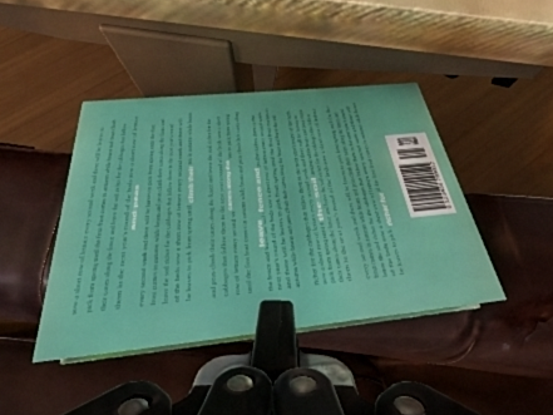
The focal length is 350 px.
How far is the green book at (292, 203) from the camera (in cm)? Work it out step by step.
Physical size ≈ 23.5 cm
Edges: (56, 235), (457, 182)
Size in pixels = √((457 − 56)² + (235 − 182)²) = 404 px
Distance from the camera = focal length × physical size ÷ size in pixels = 350 × 23.5 ÷ 404 = 20.4 cm
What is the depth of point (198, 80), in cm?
30.1
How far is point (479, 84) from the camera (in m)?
1.044
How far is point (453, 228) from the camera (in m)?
0.202
